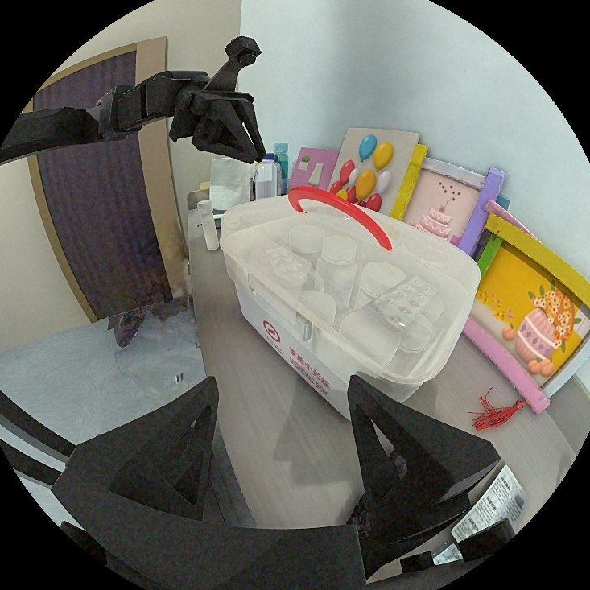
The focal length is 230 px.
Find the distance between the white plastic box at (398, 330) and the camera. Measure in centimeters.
8.6 cm

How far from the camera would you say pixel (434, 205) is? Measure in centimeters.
27.9 cm

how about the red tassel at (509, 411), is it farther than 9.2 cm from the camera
Yes

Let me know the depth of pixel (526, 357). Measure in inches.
6.4 in

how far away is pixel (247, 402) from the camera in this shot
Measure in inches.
7.0 in

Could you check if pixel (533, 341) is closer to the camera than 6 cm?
No

